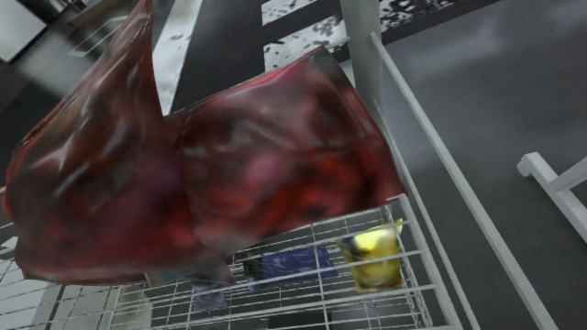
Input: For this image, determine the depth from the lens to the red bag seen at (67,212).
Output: ~142 mm
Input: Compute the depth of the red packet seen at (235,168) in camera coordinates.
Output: ~160 mm
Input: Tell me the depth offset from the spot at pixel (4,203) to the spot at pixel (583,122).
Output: ~528 mm
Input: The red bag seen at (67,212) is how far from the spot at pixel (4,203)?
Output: ~117 mm
